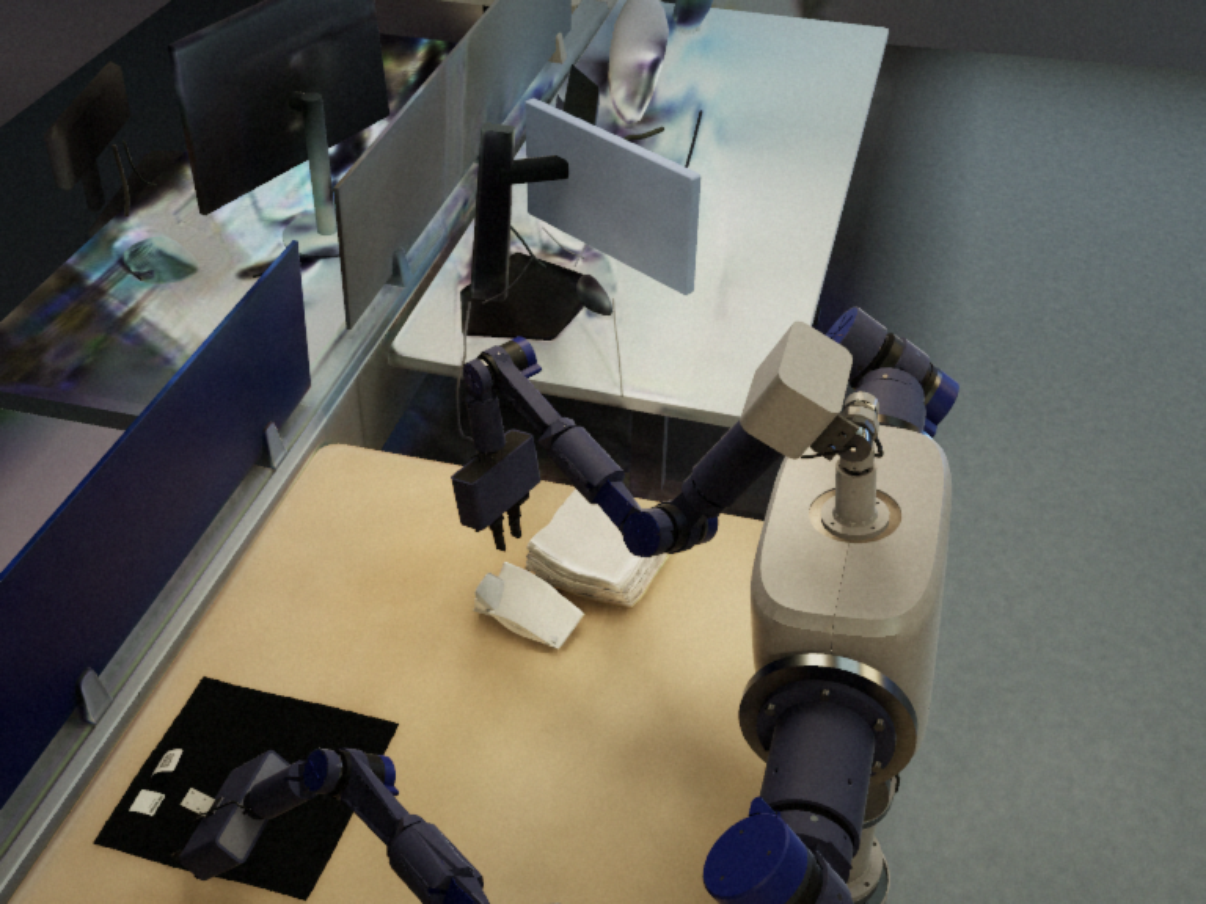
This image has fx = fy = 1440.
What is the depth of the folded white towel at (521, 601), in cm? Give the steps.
Actual size ≈ 16.1 cm
Endpoints: (481, 580), (574, 629)
Size in the image = √((574 - 481)² + (629 - 580)²) = 105 px
Distance from the camera = focal length × actual size / size in the image = 1440 × 16.1 / 105 = 220.8 cm
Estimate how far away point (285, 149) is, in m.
3.06
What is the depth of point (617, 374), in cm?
266.7
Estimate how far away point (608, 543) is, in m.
2.28
